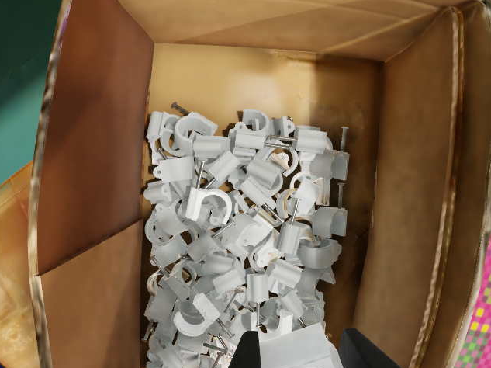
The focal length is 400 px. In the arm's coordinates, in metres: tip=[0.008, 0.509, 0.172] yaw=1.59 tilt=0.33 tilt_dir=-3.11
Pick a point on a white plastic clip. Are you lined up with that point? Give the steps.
White plastic clip: at (202, 305)
Spot straight below the gripper: (266, 227)
Offset right in the image ≈ -0.036 m
Offset up in the image ≈ -0.034 m
Image right, in the arm's axes = (cos(yaw), sin(yaw)) = (cos(1.59), sin(1.59)) = (-0.019, 1.000)
Image up, in the arm's axes = (-sin(yaw), cos(yaw)) = (-1.000, -0.019)
Move = offset right × image right + offset up × image up = -0.036 × (-0.019, 1.000) + (-0.034) × (-1.000, -0.019) = (0.035, -0.035) m
New position = tip + move = (0.008, 0.509) + (0.035, -0.035) = (0.043, 0.474) m
Distance to move = √(0.035² + (-0.035)²) = 0.049 m
Lined up (within 0.02 m)? 0.049 ≥ 0.02, so no
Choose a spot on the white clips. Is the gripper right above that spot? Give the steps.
White clips: at (294, 295)
Spot straight below the gripper: (266, 227)
Offset right in the image ≈ 0.015 m
Offset up in the image ≈ -0.035 m
Image right, in the arm's axes = (cos(yaw), sin(yaw)) = (cos(1.59), sin(1.59)) = (-0.019, 1.000)
Image up, in the arm's axes = (-sin(yaw), cos(yaw)) = (-1.000, -0.019)
Move = offset right × image right + offset up × image up = 0.015 × (-0.019, 1.000) + (-0.035) × (-1.000, -0.019) = (0.035, 0.016) m
New position = tip + move = (0.008, 0.509) + (0.035, 0.016) = (0.043, 0.525) m
Distance to move = √(0.035² + 0.016²) = 0.038 m
Lined up (within 0.02 m)? 0.038 ≥ 0.02, so no
